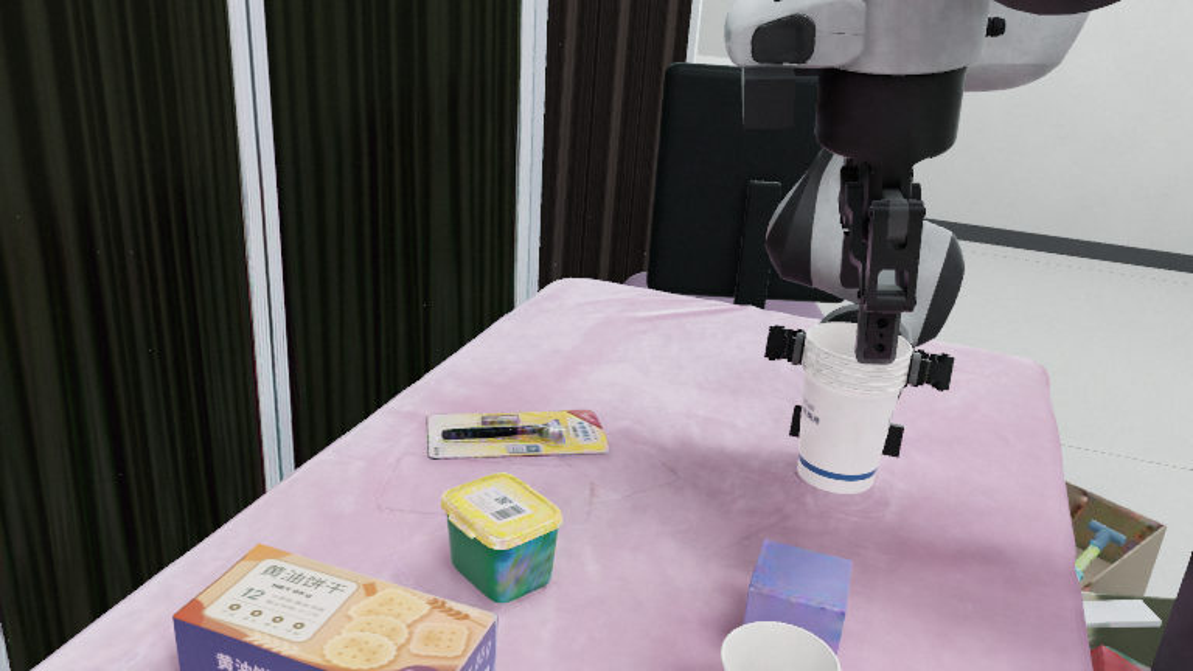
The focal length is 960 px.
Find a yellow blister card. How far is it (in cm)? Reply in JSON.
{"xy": [575, 438], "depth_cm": 101.9}
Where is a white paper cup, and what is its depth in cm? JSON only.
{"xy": [841, 445], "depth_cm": 66.2}
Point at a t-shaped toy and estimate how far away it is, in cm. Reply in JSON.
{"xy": [1105, 536], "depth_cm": 160.0}
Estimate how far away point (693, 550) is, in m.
0.849
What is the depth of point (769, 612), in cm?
67.8
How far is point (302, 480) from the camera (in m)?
0.913
